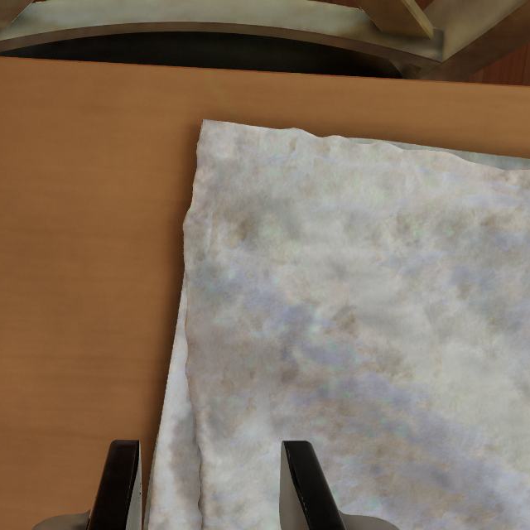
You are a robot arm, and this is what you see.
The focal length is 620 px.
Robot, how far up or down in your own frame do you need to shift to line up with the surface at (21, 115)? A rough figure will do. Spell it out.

up: nine centimetres

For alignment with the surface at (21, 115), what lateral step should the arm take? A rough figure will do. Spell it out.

left: six centimetres

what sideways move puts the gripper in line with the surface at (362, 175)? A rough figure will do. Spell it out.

right: five centimetres

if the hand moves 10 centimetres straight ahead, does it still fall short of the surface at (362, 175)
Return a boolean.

false

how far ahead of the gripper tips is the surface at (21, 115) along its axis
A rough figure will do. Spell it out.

six centimetres

